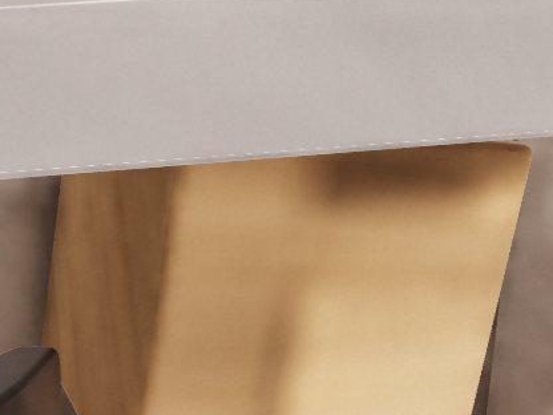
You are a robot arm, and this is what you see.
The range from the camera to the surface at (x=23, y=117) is 7 centimetres.
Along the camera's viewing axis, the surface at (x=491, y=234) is 13 centimetres out.
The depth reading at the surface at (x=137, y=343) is 12 centimetres.
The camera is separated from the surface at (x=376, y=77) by 8 centimetres.
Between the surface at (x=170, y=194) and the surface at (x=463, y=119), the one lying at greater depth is the surface at (x=170, y=194).
